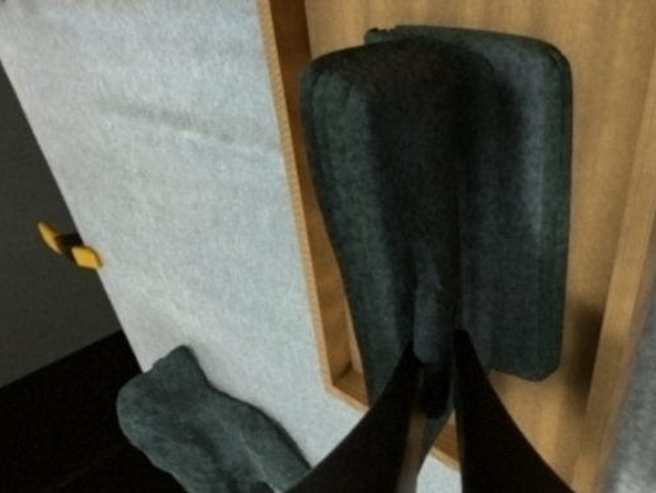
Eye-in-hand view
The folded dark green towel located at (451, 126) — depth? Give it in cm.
15 centimetres
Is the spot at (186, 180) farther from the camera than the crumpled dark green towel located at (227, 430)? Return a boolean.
False
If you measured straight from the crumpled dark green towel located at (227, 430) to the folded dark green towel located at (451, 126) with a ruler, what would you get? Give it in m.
0.42 metres
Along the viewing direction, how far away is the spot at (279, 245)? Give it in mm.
326 millimetres
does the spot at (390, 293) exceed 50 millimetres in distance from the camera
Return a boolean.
True
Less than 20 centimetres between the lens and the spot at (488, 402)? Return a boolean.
True
